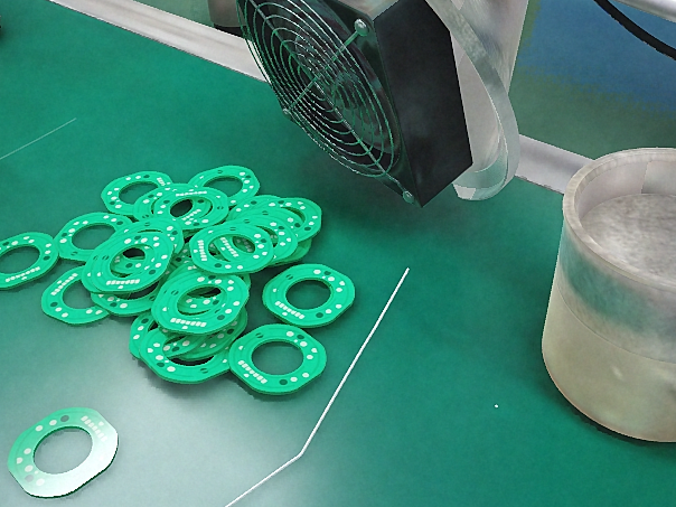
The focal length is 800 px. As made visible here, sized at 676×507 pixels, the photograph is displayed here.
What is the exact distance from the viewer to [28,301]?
39.6cm

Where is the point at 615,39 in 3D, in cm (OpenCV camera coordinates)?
(22.0, -17.0, 63.7)

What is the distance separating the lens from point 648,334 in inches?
11.20

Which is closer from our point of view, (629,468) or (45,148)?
(629,468)

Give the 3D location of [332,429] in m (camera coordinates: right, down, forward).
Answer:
(-0.002, 0.072, 0.330)

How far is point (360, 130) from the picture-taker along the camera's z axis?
43.7 cm

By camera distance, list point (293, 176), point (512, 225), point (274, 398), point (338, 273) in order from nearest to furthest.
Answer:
point (274, 398), point (338, 273), point (512, 225), point (293, 176)

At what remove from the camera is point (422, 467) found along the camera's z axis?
12.36 inches

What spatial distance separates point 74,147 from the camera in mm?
505

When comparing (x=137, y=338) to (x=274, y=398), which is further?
(x=137, y=338)

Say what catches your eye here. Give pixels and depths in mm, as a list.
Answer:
- green ring circuit board (90, 424): 333 mm

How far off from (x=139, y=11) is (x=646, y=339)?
20.24 inches

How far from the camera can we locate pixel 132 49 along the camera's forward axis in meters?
0.608

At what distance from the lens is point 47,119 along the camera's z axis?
20.99 inches

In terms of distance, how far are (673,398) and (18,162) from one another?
391 mm

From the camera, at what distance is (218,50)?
59.7 centimetres

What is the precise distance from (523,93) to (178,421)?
363 mm
